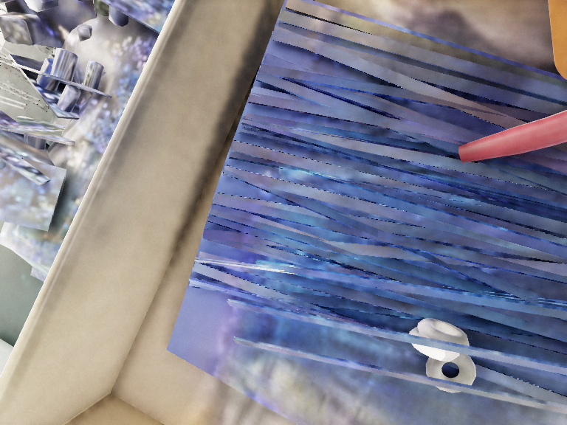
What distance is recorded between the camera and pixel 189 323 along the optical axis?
0.494ft

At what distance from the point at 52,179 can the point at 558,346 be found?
7.91 inches

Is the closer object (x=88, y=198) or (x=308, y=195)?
(x=88, y=198)

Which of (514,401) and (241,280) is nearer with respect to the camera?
(514,401)

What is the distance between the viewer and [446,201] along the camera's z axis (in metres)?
0.119

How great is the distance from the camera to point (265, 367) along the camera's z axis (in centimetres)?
14.4

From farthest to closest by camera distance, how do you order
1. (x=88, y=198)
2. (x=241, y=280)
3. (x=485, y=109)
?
(x=241, y=280)
(x=485, y=109)
(x=88, y=198)

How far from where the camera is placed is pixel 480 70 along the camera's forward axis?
11.8cm

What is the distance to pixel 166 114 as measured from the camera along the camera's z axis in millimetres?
110

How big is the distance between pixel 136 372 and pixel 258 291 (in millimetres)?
74

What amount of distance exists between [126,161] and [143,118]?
14mm

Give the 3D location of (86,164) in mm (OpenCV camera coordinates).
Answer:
(-86, -21, 148)

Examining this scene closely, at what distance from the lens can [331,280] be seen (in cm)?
13.3

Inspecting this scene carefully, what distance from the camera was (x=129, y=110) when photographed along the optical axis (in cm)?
9.6

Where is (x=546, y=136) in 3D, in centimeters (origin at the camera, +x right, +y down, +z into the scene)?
(7.9, -2.3, 10.1)

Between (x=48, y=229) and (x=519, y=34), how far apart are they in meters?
0.201

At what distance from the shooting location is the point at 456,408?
0.127 m

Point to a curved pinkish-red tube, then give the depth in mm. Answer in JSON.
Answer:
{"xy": [523, 141], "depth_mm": 105}
